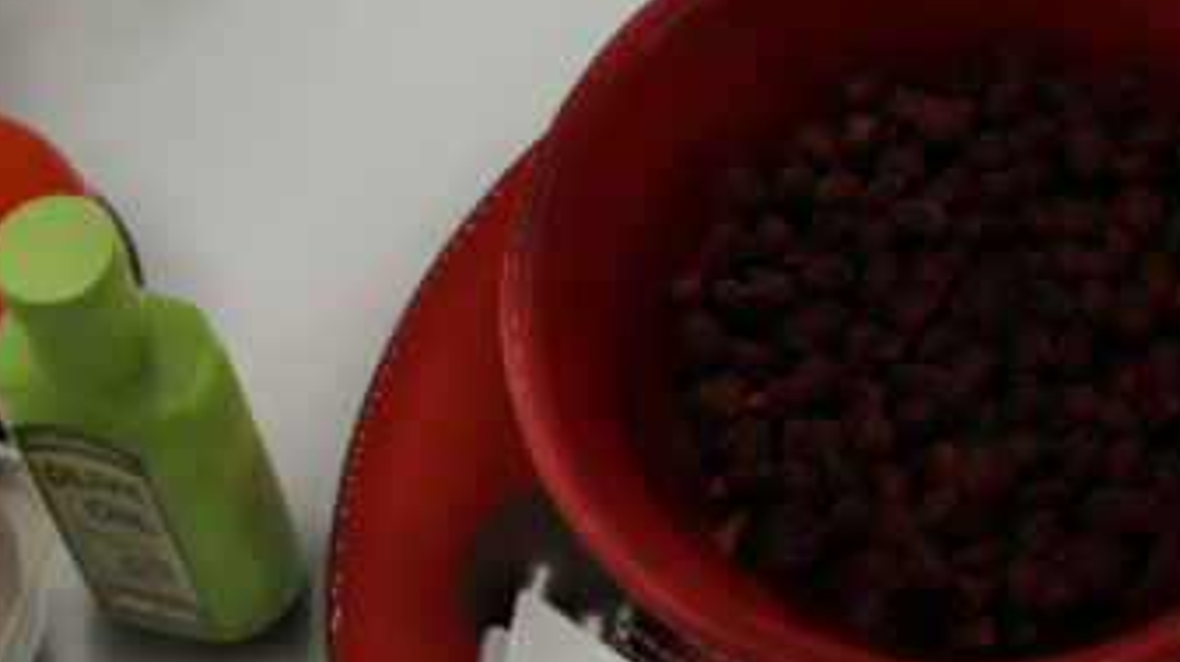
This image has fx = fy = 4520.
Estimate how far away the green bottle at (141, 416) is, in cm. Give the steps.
Physical size ≈ 4.1 cm
Opposite edges: (28, 474), (233, 371)
Size in the image = sqrt((233 - 28)^2 + (474 - 371)^2) = 229 px
Distance from the camera = focal length * physical size / size in the image = 4520 * 4.1 / 229 = 80.9 cm
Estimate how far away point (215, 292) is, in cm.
86.0
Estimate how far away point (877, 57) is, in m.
0.840
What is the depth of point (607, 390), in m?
0.801
